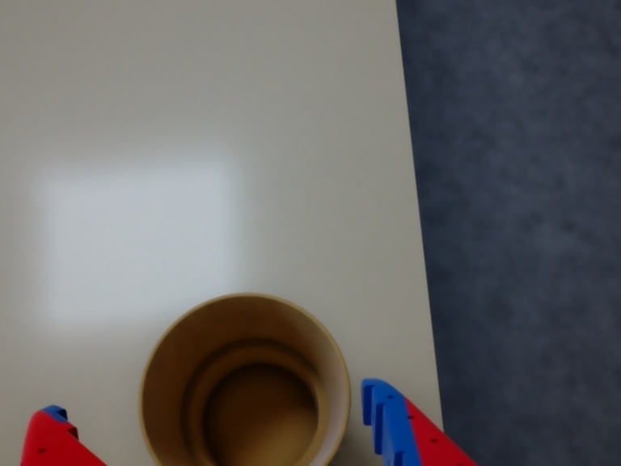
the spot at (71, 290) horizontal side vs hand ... Left
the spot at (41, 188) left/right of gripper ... Left
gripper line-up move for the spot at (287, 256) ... Left by 0.009 m; up by 0.004 m
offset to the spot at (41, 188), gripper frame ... Left by 0.106 m; up by 0.026 m; forward by 0.102 m
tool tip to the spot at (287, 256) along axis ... 0.085 m
